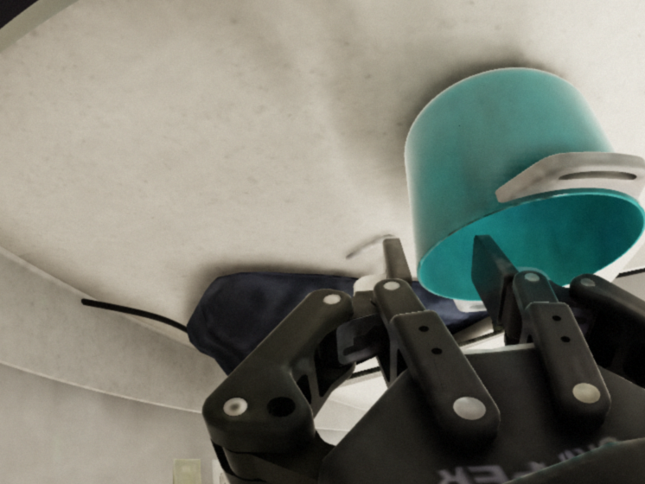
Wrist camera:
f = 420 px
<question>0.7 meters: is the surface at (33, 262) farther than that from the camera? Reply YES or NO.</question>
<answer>NO</answer>
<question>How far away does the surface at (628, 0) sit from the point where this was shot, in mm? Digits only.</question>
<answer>130</answer>
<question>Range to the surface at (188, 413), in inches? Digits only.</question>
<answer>23.7</answer>
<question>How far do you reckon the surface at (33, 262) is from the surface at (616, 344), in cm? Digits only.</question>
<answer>44.7</answer>
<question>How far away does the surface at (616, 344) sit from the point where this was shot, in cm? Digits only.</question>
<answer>10.9</answer>
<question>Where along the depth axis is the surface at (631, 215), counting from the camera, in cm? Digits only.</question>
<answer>16.4</answer>
